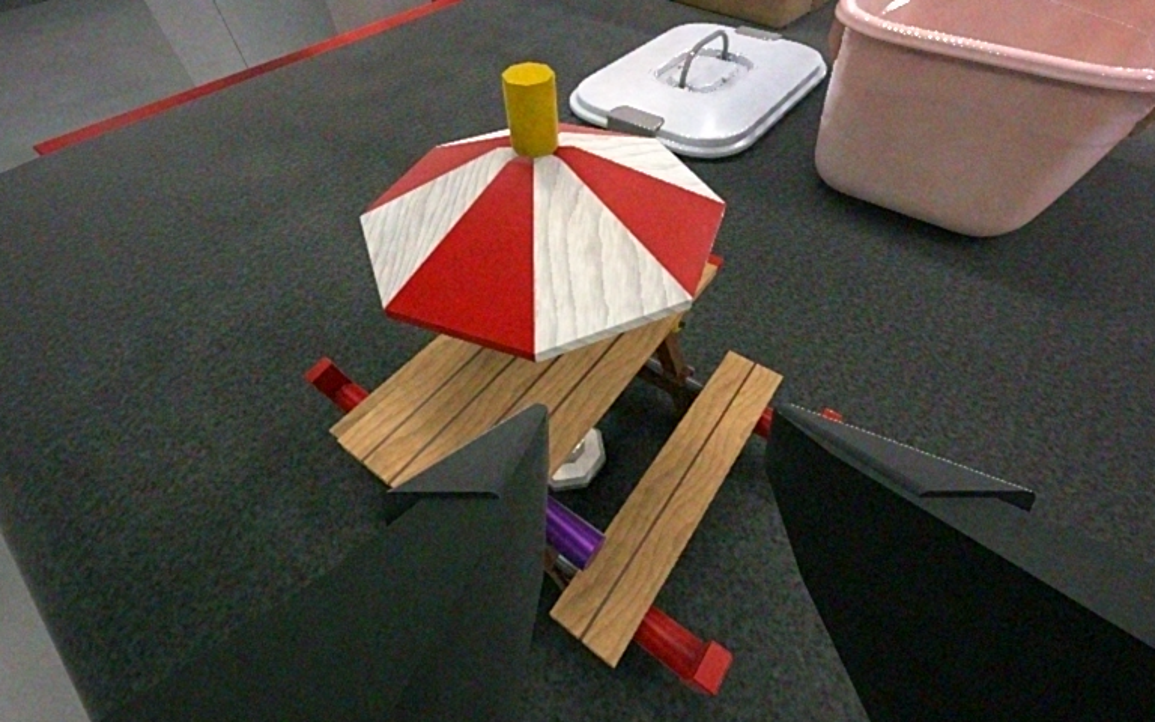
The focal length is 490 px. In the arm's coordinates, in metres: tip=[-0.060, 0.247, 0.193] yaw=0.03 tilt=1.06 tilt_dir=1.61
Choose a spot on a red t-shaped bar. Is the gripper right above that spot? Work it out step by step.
Red t-shaped bar: pixel (677, 641)
Spot straight below the gripper: (615, 629)
Error right in the image ≈ 0.024 m
Error up in the image ≈ -0.003 m
Image right, in the arm's axes = (cos(yaw), sin(yaw)) = (cos(0.03), sin(0.03)) = (1.000, 0.030)
Image up, in the arm's axes = (-sin(yaw), cos(yaw)) = (-0.030, 1.000)
Move = error right × image right + error up × image up = 0.024 × (1.000, 0.030) + (-0.003) × (-0.030, 1.000) = (0.024, -0.002) m
Goal = tip + move = (-0.060, 0.247) + (0.024, -0.002) = (-0.036, 0.245) m
Distance to move = √(0.024² + (-0.002)²) = 0.024 m
Lined up (within 0.02 m)? 0.024 ≥ 0.02, so no
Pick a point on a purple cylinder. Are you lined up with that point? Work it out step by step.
Purple cylinder: pixel (573, 530)
Spot straight below the gripper: (615, 629)
Error right in the image ≈ -0.016 m
Error up in the image ≈ 0.026 m
Image right, in the arm's axes = (cos(yaw), sin(yaw)) = (cos(0.03), sin(0.03)) = (1.000, 0.030)
Image up, in the arm's axes = (-sin(yaw), cos(yaw)) = (-0.030, 1.000)
Move = error right × image right + error up × image up = -0.016 × (1.000, 0.030) + 0.026 × (-0.030, 1.000) = (-0.017, 0.026) m
Goal = tip + move = (-0.060, 0.247) + (-0.017, 0.026) = (-0.077, 0.273) m
Distance to move = √((-0.017)² + 0.026²) = 0.031 m
Lined up (within 0.02 m)? 0.031 ≥ 0.02, so no
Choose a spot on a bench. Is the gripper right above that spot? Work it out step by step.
Bench: pixel (672, 510)
Spot straight below the gripper: (615, 629)
Error right in the image ≈ 0.027 m
Error up in the image ≈ 0.047 m
Image right, in the arm's axes = (cos(yaw), sin(yaw)) = (cos(0.03), sin(0.03)) = (1.000, 0.030)
Image up, in the arm's axes = (-sin(yaw), cos(yaw)) = (-0.030, 1.000)
Move = error right × image right + error up × image up = 0.027 × (1.000, 0.030) + 0.047 × (-0.030, 1.000) = (0.026, 0.048) m
Goal = tip + move = (-0.060, 0.247) + (0.026, 0.048) = (-0.034, 0.295) m
Distance to move = √(0.026² + 0.048²) = 0.055 m
Lined up (within 0.02 m)? 0.055 ≥ 0.02, so no
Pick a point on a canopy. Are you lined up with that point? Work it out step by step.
Canopy: pixel (495, 245)
Spot straight below the gripper: (615, 629)
Error right in the image ≈ -0.036 m
Error up in the image ≈ 0.073 m
Image right, in the arm's axes = (cos(yaw), sin(yaw)) = (cos(0.03), sin(0.03)) = (1.000, 0.030)
Image up, in the arm's axes = (-sin(yaw), cos(yaw)) = (-0.030, 1.000)
Move = error right × image right + error up × image up = -0.036 × (1.000, 0.030) + 0.073 × (-0.030, 1.000) = (-0.038, 0.072) m
Goal = tip + move = (-0.060, 0.247) + (-0.038, 0.072) = (-0.098, 0.319) m
Distance to move = √((-0.038)² + 0.072²) = 0.081 m
Lined up (within 0.02 m)? 0.081 ≥ 0.02, so no
